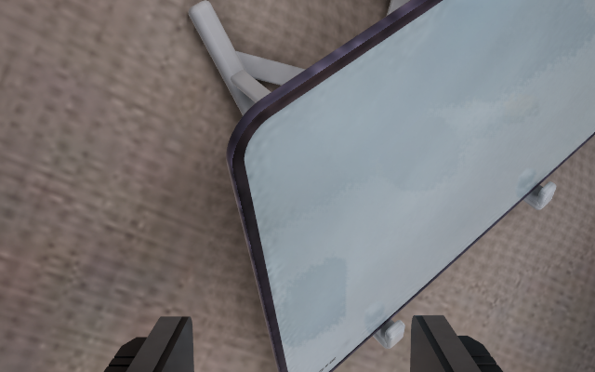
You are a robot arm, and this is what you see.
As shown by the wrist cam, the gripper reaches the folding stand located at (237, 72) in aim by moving up.
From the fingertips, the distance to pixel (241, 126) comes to six centimetres.
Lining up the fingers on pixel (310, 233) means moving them zero centimetres right and one centimetre up.
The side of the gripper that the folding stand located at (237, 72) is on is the left.
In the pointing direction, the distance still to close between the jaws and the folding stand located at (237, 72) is twenty centimetres.
